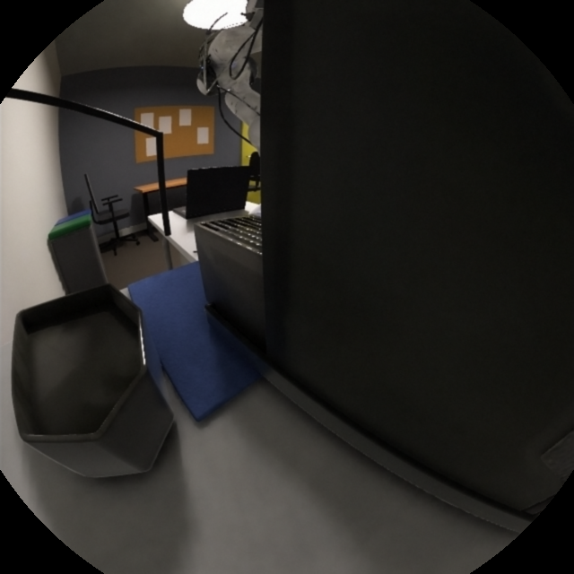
The point at (x=222, y=238) sits 13.9 centimeters from the camera.
The image puts the point at (x=221, y=470) at a depth of 9.6 centimeters.
The image puts the point at (x=357, y=89) at a depth of 4.7 centimeters.
The camera is separated from the point at (x=306, y=374) by 11.7 centimeters.
In camera coordinates, the point at (x=277, y=334) has a depth of 12.3 centimeters.
